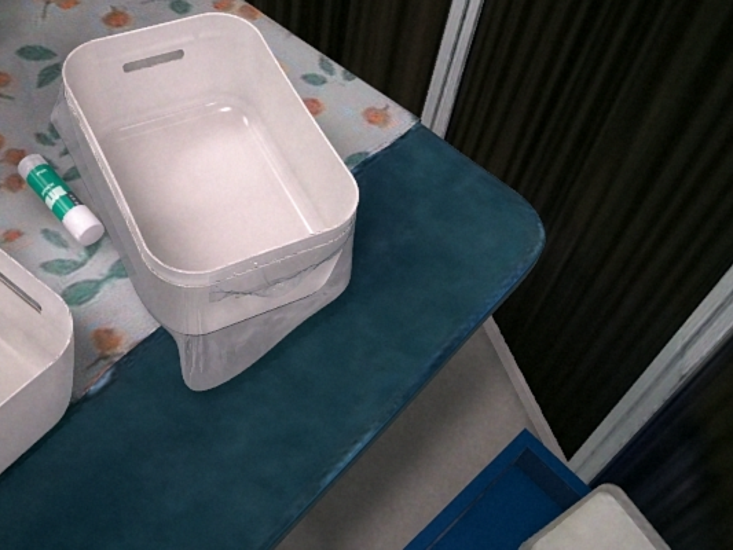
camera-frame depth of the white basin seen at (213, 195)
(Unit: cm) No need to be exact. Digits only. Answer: 78
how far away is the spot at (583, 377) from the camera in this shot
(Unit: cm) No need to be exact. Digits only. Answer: 131
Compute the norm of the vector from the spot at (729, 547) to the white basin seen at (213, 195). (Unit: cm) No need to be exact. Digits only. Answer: 81
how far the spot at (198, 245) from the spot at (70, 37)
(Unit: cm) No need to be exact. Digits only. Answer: 29
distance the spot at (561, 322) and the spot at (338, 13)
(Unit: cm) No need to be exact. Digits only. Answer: 61
